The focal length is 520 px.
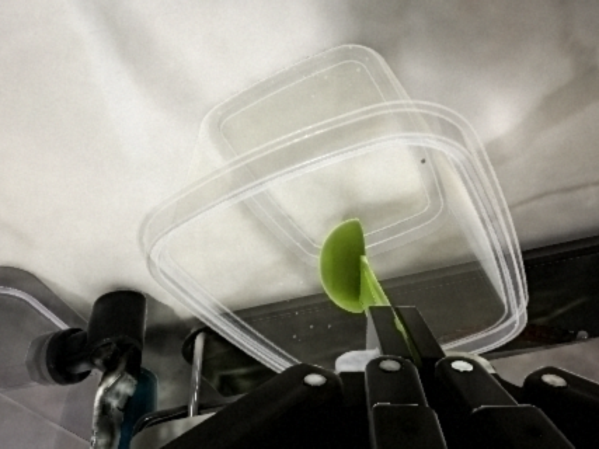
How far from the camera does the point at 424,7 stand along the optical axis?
182 mm

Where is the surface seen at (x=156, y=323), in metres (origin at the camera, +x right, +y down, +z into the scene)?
(-0.090, 0.062, 0.329)

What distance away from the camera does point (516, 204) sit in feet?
0.892

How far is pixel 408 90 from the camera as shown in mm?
209

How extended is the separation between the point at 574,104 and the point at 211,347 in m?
0.252

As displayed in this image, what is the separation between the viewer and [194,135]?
21.5 centimetres

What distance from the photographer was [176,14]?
17.4cm

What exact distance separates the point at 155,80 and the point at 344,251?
0.100m

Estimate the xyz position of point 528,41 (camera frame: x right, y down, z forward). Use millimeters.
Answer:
(85, -68, 197)

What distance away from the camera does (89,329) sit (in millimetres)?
280

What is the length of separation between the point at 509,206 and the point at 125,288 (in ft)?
0.700

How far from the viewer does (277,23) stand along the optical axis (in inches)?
7.11

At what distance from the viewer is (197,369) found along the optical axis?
0.293 metres

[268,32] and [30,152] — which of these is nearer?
[268,32]

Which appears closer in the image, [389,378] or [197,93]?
[389,378]

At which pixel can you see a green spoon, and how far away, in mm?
(340, 271), 217 mm

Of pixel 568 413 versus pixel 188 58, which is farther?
pixel 188 58

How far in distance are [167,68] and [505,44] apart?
0.411 feet
